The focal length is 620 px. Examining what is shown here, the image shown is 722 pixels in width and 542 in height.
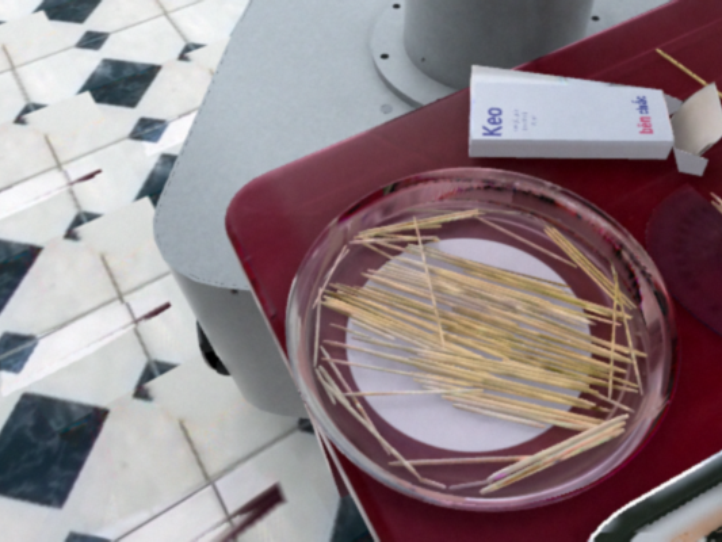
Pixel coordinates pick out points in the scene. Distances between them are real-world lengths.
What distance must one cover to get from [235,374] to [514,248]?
434 mm

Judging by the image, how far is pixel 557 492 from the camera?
20.8 cm

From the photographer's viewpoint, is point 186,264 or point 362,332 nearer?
point 362,332

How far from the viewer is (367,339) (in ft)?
0.823

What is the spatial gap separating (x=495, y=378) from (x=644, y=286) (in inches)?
3.03

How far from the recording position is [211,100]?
0.610 meters

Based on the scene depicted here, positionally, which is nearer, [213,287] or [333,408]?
[333,408]

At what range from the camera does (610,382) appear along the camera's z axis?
0.760 ft

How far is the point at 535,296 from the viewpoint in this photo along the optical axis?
262mm

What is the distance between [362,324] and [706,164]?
18.5 cm

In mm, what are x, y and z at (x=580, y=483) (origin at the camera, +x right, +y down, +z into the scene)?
(75, 73, 209)

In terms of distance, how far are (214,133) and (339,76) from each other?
0.451 ft

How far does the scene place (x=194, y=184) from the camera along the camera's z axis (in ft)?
1.795

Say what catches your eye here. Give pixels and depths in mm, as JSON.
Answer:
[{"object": "clear round dish", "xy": [485, 239], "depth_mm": 281}, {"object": "toothpick", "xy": [557, 454], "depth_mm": 219}, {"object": "white glue carton", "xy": [503, 115], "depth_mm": 310}, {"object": "protractor", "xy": [717, 263], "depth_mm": 265}]

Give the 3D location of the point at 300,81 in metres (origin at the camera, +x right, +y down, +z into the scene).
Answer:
(-0.060, -0.188, 0.619)

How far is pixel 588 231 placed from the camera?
10.84 inches

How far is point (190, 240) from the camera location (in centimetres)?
51.2

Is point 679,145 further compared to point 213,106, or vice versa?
point 213,106
